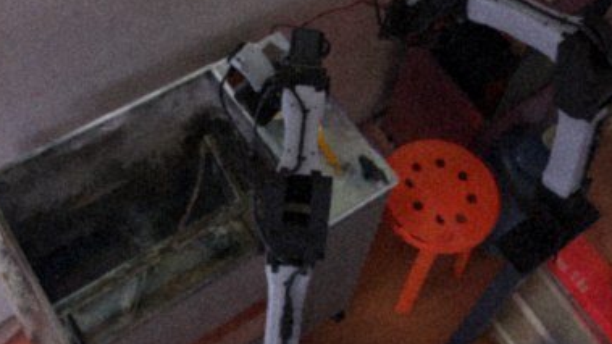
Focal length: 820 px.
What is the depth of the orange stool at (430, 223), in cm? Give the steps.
Actual size ≈ 25.1 cm
Opposite edges: (392, 228), (498, 216)
Apparent size = √((498 − 392)² + (228 − 216)²) = 107 px
Depth = focal length × actual size ÷ apparent size = 820 × 25.1 ÷ 107 = 192.4 cm
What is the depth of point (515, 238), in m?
1.468
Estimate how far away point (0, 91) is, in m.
1.445
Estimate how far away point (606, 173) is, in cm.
172.3
